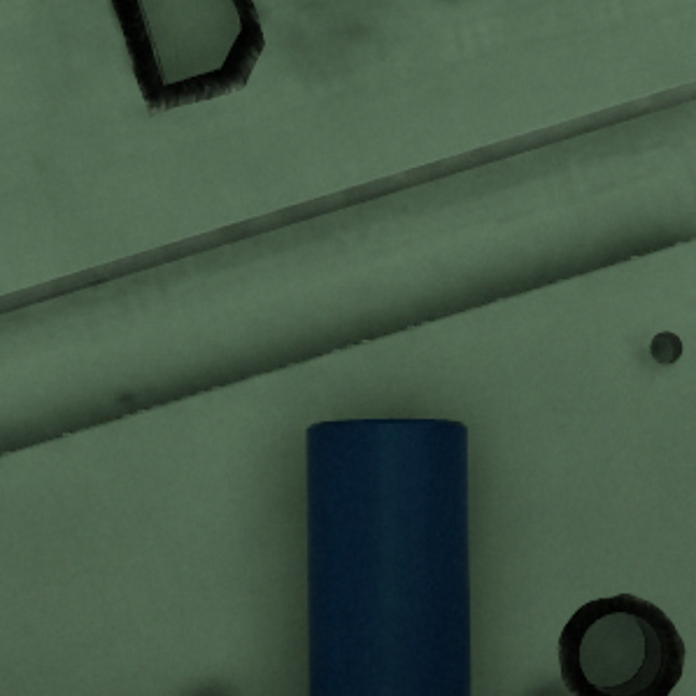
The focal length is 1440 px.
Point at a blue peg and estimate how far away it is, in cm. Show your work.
Location: (359, 687)
Edge pixels: (307, 687), (472, 685)
Size in the image = √((472 − 307)² + (687 − 685)²) = 165 px
Physical size ≈ 1.6 cm
Depth = focal length × physical size ÷ size in the image = 1440 × 1.6 ÷ 165 = 14.0 cm
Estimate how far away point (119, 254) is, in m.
0.15
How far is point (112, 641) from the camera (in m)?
0.15
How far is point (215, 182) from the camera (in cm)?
15.1
